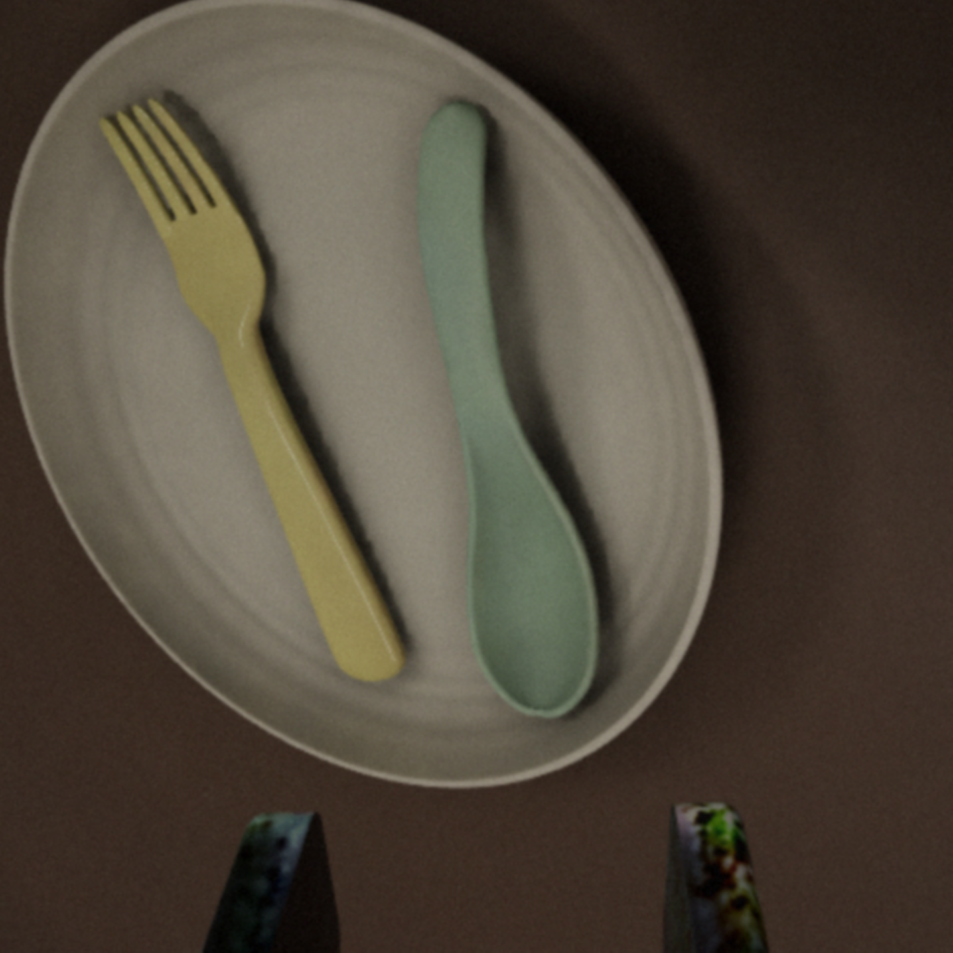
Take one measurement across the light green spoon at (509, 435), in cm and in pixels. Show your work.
Actual size: about 14.7 cm
Endpoints: (467, 101), (546, 717)
Size in the image = sqrt((546 - 467)^2 + (717 - 101)^2) = 621 px
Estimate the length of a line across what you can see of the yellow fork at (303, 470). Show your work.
Actual size: about 15.7 cm
Endpoints: (145, 109), (393, 675)
Size in the image = sqrt((393 - 145)^2 + (675 - 109)^2) = 618 px
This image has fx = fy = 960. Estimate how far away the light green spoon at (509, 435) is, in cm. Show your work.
Distance = focal length * actual size / size in the image = 960 * 14.7 / 621 = 22.7 cm
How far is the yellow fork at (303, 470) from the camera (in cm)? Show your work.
Distance = focal length * actual size / size in the image = 960 * 15.7 / 618 = 24.4 cm
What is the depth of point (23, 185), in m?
0.231
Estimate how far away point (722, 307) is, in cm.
20.8
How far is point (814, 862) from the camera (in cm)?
25.7
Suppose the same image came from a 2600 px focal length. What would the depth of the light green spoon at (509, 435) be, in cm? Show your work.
Distance = focal length * actual size / size in the image = 2600 * 14.7 / 621 = 61.5 cm
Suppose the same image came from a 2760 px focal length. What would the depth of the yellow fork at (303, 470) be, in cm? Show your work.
Distance = focal length * actual size / size in the image = 2760 * 15.7 / 618 = 70.1 cm
